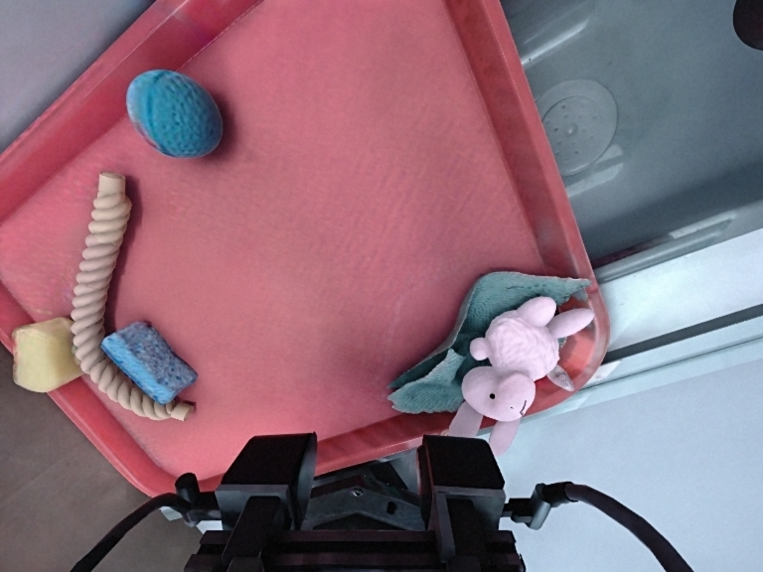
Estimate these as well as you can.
The lateral correction needed for the pink bunny @ [527, 354] is to the right.
The lateral shift required before the jaws line up with the cream twisted rope @ [119, 208] is 160 millimeters left.
With respect to the fingers, the blue sponge @ [169, 372] is located on the left.
In my own camera frame, to point at the pink bunny @ [527, 354] I have to go up.
